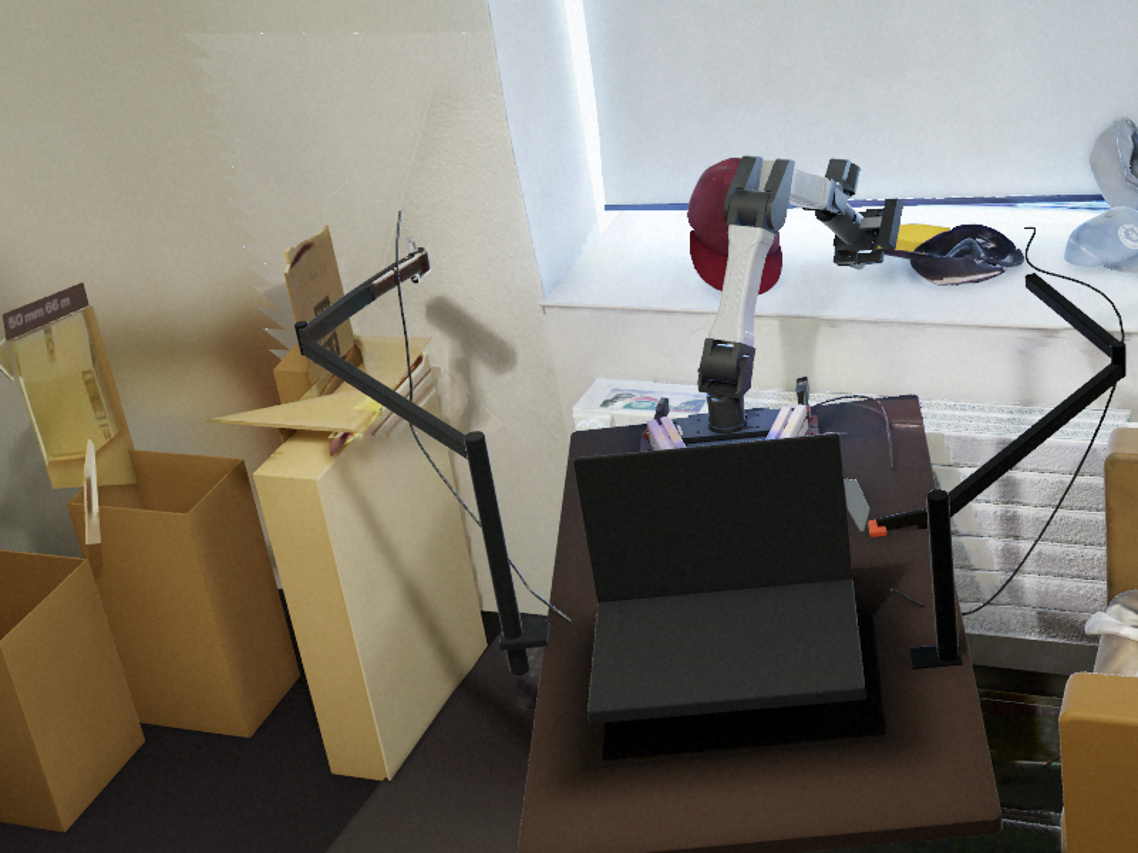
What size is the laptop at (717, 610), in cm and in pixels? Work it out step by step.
Actual size ~ 35.7 cm
Opposite edges: (703, 445), (727, 712)
Apparent size = sqrt((727 - 703)**2 + (712 - 445)**2) = 268 px
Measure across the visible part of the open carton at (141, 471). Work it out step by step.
Actual size ~ 97.0 cm
Opposite edges: (65, 290), (252, 734)
Apparent size = sqrt((252 - 65)**2 + (734 - 290)**2) = 482 px
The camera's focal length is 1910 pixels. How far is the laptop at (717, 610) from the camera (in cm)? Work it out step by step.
Depth = focal length * actual size / apparent size = 1910 * 35.7 / 268 = 254.4 cm
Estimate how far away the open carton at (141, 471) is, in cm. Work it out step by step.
Depth = focal length * actual size / apparent size = 1910 * 97.0 / 482 = 384.4 cm
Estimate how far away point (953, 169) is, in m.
3.792
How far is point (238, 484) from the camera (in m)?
3.807
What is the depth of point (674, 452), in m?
2.566
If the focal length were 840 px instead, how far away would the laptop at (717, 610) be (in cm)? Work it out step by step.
Depth = focal length * actual size / apparent size = 840 * 35.7 / 268 = 111.9 cm
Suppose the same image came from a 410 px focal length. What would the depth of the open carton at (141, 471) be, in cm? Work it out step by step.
Depth = focal length * actual size / apparent size = 410 * 97.0 / 482 = 82.5 cm
